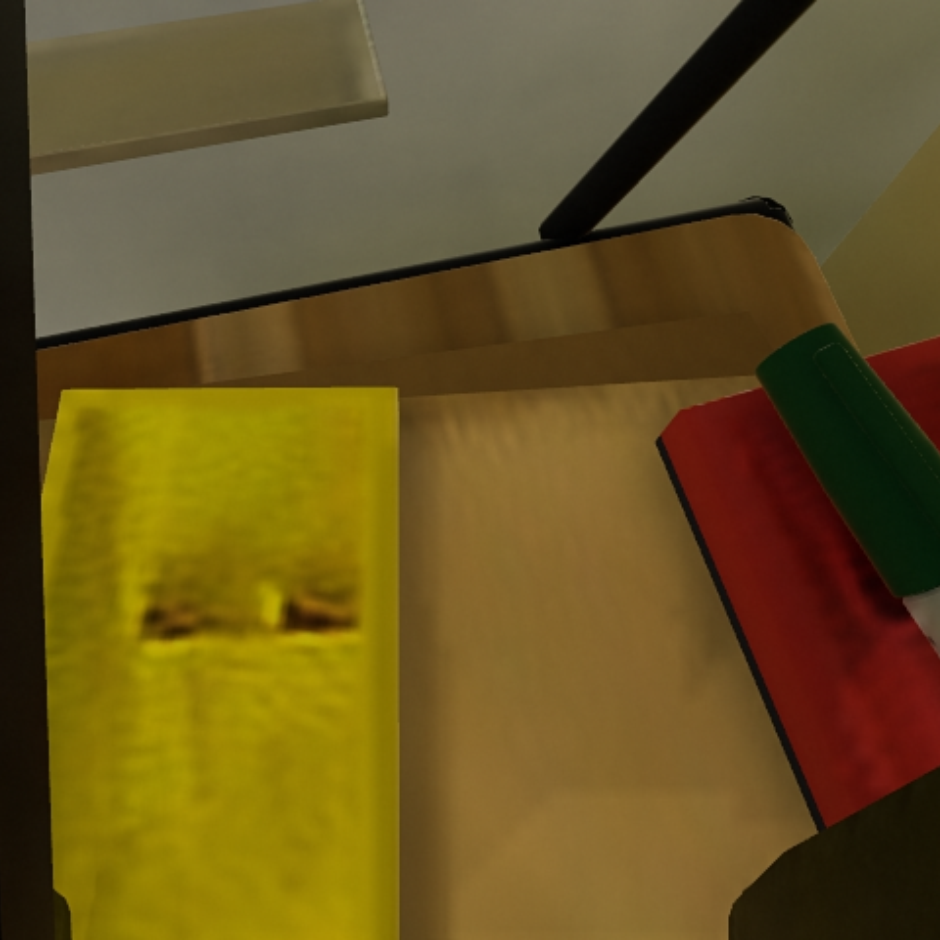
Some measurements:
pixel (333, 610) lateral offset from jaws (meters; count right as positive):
-0.01
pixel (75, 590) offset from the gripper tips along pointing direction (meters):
0.03
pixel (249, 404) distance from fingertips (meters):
0.08
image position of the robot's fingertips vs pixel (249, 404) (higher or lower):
lower
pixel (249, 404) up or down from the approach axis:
up
